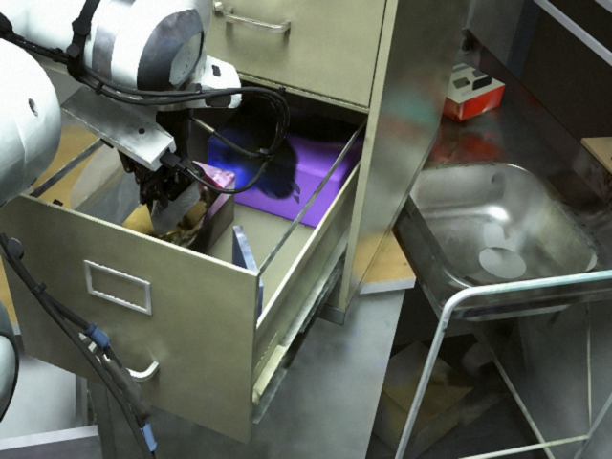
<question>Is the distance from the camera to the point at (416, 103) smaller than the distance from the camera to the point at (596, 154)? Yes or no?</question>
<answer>yes</answer>
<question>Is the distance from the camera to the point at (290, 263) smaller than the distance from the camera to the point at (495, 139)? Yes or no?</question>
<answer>yes</answer>
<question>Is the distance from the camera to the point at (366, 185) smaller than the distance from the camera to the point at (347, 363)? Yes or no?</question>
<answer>yes</answer>
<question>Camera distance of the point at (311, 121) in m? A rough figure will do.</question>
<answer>1.3 m</answer>
